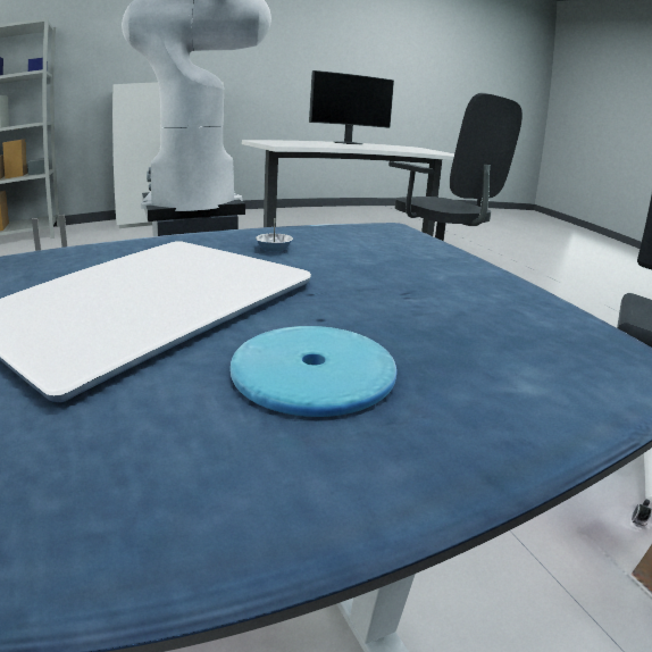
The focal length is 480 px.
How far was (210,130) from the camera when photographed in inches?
28.83

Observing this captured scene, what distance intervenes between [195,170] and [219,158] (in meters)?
0.053

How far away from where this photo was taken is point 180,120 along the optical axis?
2.317 feet

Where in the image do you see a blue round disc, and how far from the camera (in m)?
(318, 389), 0.291 m

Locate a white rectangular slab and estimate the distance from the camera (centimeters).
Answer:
[97, 323], 34.5 centimeters

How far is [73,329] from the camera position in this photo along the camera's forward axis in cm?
33.1

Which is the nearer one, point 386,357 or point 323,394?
point 323,394

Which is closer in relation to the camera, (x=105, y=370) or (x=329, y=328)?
(x=105, y=370)

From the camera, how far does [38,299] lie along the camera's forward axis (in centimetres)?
38.3

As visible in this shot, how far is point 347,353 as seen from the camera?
0.336 m

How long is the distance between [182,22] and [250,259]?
460 mm

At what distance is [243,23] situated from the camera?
0.656 metres

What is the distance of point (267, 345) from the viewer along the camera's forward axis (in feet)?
1.114

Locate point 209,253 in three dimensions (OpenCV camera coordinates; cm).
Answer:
(-13.1, -8.2, 52.3)

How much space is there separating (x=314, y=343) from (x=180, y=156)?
53.6 cm

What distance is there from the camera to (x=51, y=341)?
0.313m

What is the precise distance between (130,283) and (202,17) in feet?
1.640

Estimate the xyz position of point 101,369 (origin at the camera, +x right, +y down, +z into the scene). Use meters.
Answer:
(-0.146, 0.028, 0.286)

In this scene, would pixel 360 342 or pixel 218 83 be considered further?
pixel 218 83
